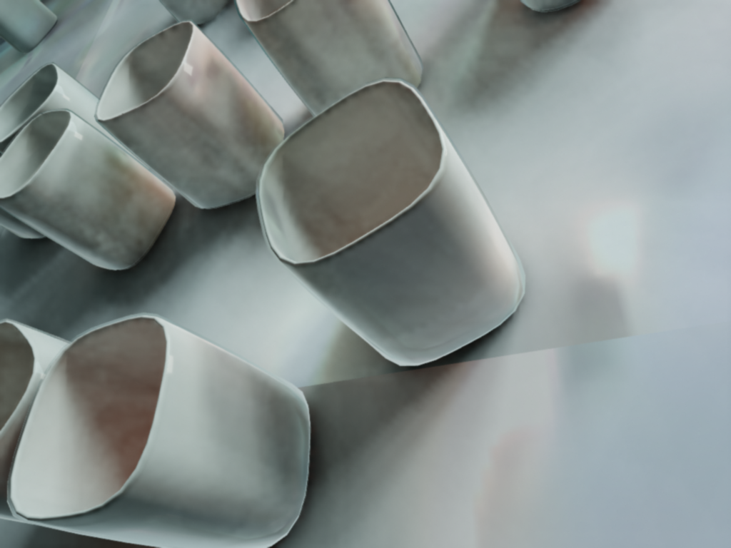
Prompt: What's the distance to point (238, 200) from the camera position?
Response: 36.4 centimetres.

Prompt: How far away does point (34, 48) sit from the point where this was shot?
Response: 79.8 centimetres.

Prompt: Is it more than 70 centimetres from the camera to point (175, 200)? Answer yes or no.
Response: No.

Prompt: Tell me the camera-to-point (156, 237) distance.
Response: 39.1 centimetres.

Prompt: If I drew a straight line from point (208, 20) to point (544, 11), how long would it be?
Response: 35.4 centimetres.

